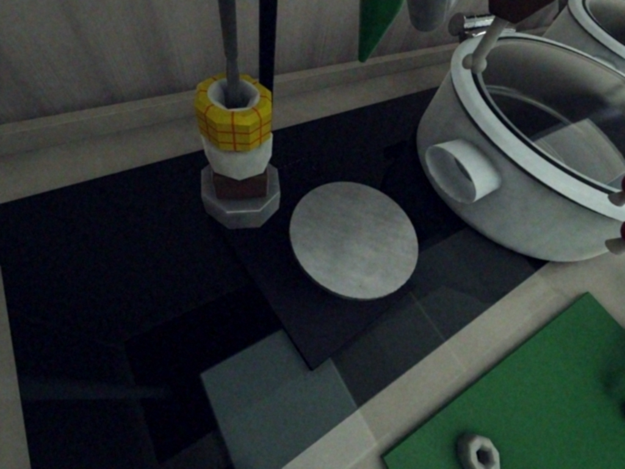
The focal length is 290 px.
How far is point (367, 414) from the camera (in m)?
0.256
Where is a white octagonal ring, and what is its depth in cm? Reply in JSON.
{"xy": [478, 443], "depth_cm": 23.7}
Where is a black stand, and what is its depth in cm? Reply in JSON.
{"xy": [353, 272], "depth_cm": 21.2}
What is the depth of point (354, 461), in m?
0.238
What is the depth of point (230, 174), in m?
0.126
